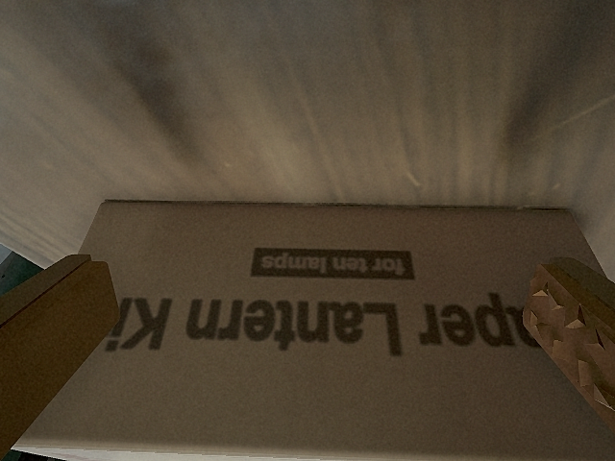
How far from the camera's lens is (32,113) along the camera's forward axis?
3.40 inches

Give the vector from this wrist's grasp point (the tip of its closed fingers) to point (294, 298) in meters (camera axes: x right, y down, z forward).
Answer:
(-0.005, 0.006, 0.025)

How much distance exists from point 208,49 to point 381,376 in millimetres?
77

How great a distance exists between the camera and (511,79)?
0.249ft

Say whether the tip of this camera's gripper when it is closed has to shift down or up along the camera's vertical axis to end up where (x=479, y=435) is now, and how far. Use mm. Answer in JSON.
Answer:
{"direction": "down", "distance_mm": 29}

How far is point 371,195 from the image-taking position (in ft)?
0.345

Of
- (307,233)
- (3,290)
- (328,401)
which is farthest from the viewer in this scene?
(3,290)

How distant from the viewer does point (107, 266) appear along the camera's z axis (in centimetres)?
6.2

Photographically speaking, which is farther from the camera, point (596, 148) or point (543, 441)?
point (596, 148)

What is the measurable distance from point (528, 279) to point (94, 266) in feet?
0.318

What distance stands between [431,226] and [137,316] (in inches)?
3.18

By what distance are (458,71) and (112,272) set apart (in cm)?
9.5

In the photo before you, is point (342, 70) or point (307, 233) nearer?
point (342, 70)

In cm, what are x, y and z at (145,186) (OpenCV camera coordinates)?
(-4.7, -1.3, 10.5)

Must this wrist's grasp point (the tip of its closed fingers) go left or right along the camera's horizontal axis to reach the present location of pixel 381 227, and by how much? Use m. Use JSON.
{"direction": "right", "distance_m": 0.019}

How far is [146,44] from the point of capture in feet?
0.238

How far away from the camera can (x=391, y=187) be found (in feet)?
0.336

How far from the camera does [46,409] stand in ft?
0.249

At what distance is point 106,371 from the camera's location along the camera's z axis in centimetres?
8.0

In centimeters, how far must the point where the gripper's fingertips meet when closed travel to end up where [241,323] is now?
3.0

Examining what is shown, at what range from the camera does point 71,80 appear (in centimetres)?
7.9

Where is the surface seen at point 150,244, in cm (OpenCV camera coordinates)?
(-4.3, 0.4, 9.9)

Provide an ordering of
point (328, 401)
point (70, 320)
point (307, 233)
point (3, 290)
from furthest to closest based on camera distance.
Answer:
point (3, 290) > point (307, 233) > point (328, 401) > point (70, 320)

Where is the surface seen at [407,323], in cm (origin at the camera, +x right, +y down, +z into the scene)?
(2.3, 2.2, 8.4)

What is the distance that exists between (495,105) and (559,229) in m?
0.045

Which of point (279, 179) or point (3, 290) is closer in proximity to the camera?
point (279, 179)

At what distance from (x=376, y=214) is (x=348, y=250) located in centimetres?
1.6
